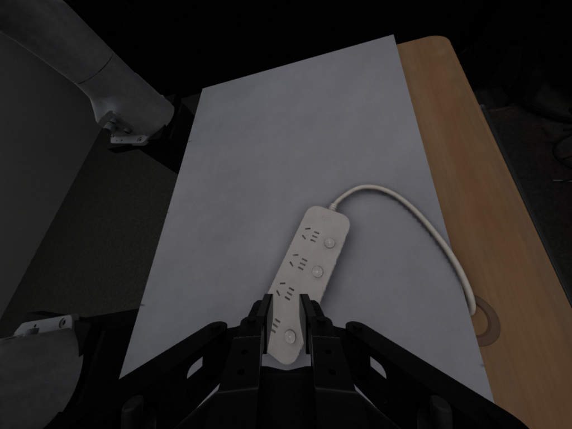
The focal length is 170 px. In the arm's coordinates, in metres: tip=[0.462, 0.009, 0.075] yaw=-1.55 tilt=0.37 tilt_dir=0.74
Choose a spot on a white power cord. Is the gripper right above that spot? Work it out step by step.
White power cord: pixel (461, 272)
Going straight down, the gripper lands at: (304, 295)
Error right in the picture: about 0.193 m
Error up in the picture: about 0.029 m
Picture right, in the arm's axes = (cos(yaw), sin(yaw)) = (cos(-1.55), sin(-1.55)) = (0.021, -1.000)
Picture up, in the arm's axes = (-sin(yaw), cos(yaw)) = (1.000, 0.021)
Move = error right * picture right + error up * picture up = 0.193 * (0.021, -1.000) + 0.029 * (1.000, 0.021) = (0.033, -0.192) m
Target = tip + move = (0.462, 0.009) + (0.033, -0.192) = (0.495, -0.183) m
Length of the move = sqrt(0.033^2 + (-0.192)^2) = 0.195 m
Lined up (within 0.02 m)? 0.195 >= 0.02, so no
